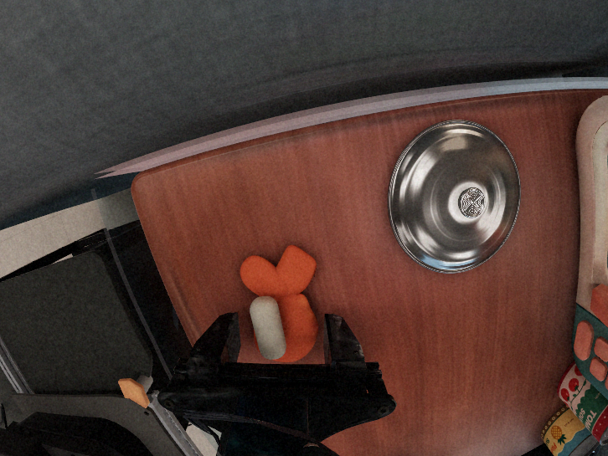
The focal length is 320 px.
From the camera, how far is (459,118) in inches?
6.56

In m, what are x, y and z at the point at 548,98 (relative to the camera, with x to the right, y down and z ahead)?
(0.168, -0.088, 0.162)

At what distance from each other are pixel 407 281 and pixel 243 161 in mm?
122

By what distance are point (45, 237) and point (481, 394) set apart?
126.8 cm

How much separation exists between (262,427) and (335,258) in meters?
0.109

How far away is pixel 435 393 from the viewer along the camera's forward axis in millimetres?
214

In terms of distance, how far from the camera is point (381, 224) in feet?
0.595

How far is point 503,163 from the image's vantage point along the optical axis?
16.4 cm

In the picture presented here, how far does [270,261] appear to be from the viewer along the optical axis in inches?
7.32

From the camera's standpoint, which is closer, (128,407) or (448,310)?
(448,310)

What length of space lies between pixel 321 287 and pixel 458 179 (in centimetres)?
10.2

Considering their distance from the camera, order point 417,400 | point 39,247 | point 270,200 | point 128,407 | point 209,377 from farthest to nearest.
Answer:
1. point 39,247
2. point 128,407
3. point 417,400
4. point 270,200
5. point 209,377

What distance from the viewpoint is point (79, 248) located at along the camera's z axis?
28.32 inches

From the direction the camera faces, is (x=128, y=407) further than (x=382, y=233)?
Yes

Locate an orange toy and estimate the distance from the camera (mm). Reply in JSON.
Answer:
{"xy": [280, 310], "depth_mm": 183}

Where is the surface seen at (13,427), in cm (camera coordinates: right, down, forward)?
(-34.7, 24.2, 21.4)

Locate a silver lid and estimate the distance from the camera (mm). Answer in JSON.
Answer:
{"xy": [473, 203], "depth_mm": 161}

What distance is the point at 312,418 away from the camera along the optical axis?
0.119 m

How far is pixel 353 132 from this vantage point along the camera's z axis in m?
0.169
